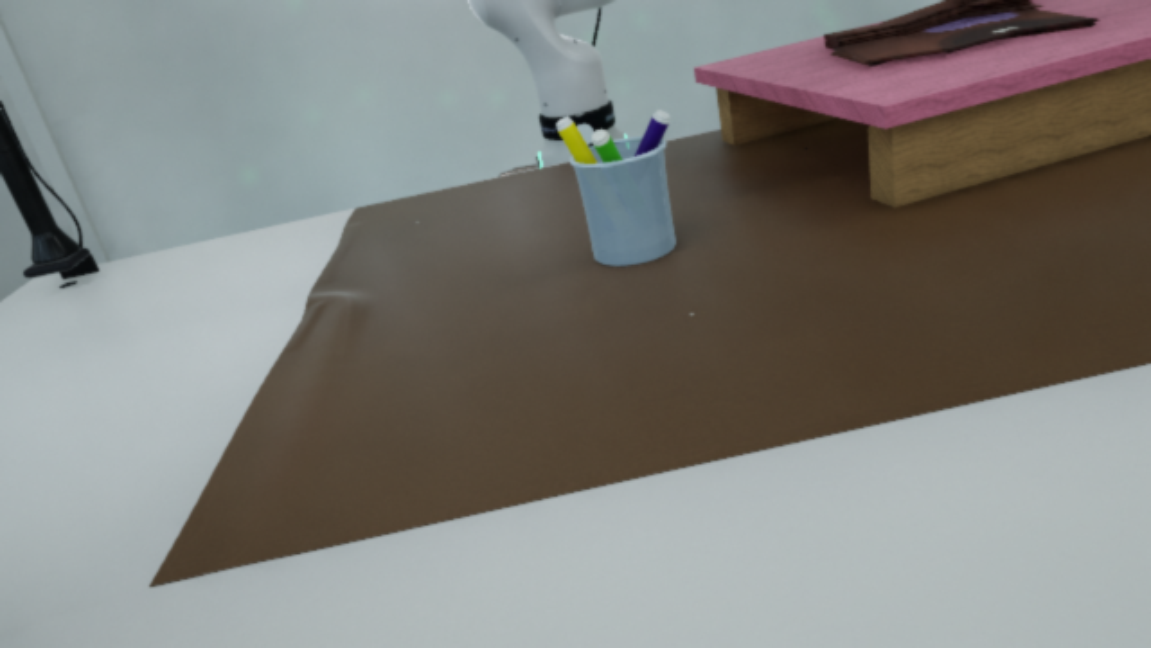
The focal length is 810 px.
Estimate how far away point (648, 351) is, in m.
0.60
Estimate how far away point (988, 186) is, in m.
0.78
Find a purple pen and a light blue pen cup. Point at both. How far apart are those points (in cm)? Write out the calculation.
Purple pen: at (659, 121), depth ≈ 74.5 cm
Light blue pen cup: at (619, 209), depth ≈ 74.8 cm
Offset across the image ≈ 8.8 cm
Depth offset = 74.8 - 74.5 = 0.3 cm
Total distance = sqrt(offset across the image^2 + depth offset^2) = sqrt(8.8^2 + 0.3^2) = 8.8 cm
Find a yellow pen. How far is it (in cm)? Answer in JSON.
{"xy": [565, 125], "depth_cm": 74.0}
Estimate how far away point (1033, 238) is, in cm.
65.1
